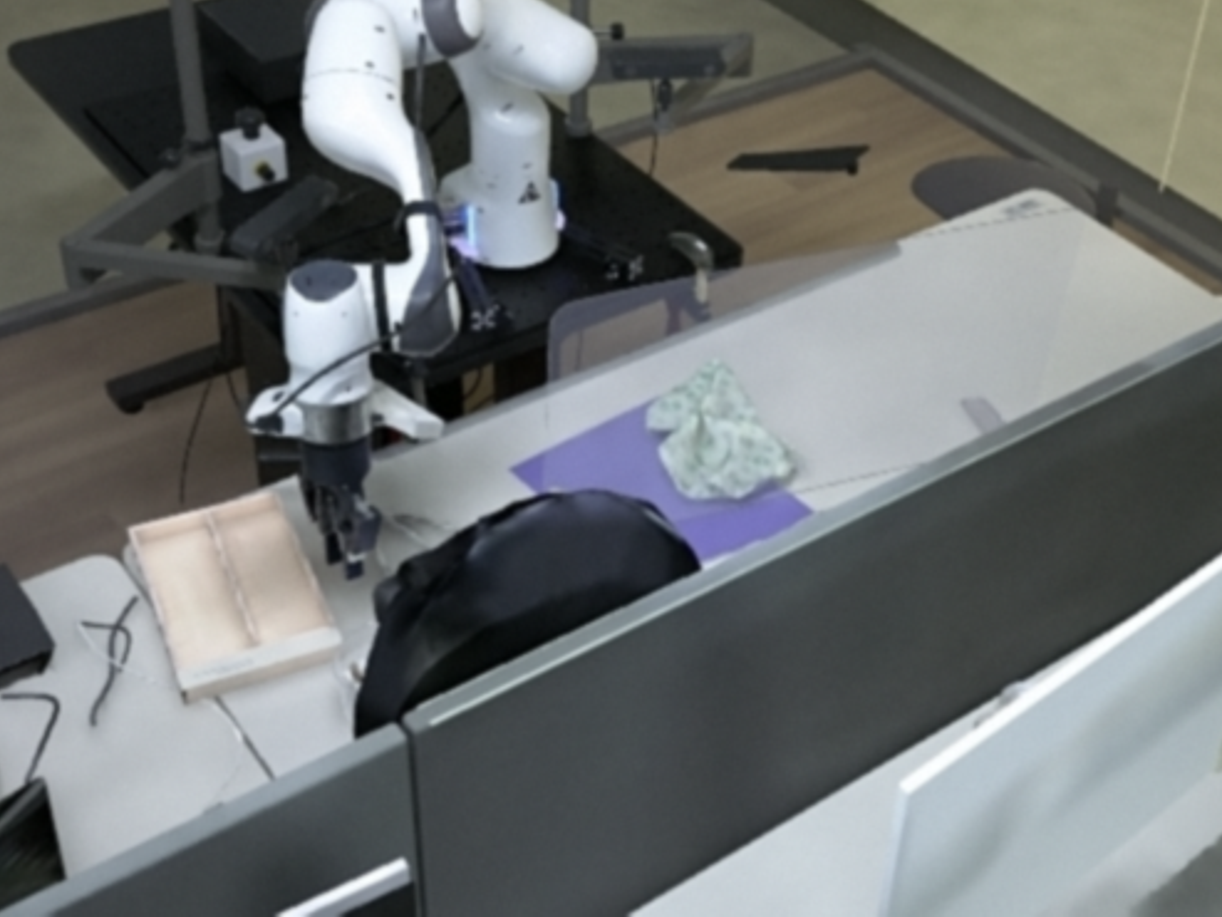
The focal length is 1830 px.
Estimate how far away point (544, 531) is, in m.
1.642
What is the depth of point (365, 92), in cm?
203.1
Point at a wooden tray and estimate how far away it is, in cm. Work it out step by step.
Location: (224, 591)
Opposite edges: (156, 619), (312, 568)
Apparent size = sqrt((312 - 156)**2 + (619 - 568)**2) = 164 px
True size ~ 18.4 cm
Depth = focal length * true size / apparent size = 1830 * 18.4 / 164 = 205.3 cm
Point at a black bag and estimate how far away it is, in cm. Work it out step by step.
Location: (477, 591)
Opposite edges: (366, 661), (658, 508)
Apparent size = sqrt((658 - 366)**2 + (661 - 508)**2) = 330 px
True size ~ 29.6 cm
Depth = focal length * true size / apparent size = 1830 * 29.6 / 330 = 164.1 cm
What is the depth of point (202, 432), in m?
3.517
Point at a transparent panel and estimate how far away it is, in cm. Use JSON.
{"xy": [732, 340], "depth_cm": 217.4}
